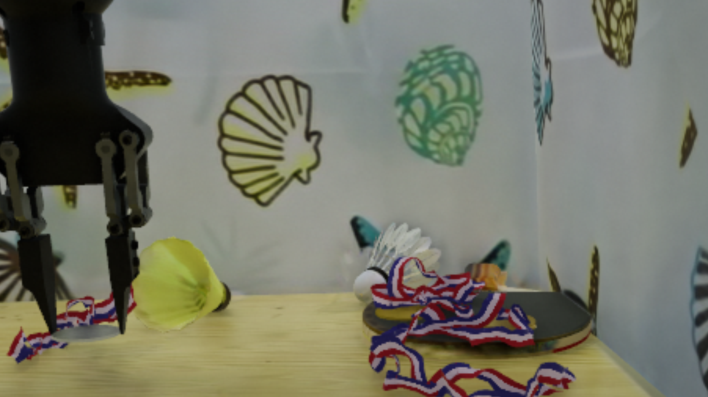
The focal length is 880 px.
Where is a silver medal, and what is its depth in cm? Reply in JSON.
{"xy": [74, 338], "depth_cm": 50.7}
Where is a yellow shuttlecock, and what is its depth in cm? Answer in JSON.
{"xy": [162, 278], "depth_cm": 68.3}
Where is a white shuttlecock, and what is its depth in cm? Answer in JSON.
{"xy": [419, 245], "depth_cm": 75.4}
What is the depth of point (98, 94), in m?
0.479
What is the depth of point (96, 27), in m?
0.472
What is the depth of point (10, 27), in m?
0.460
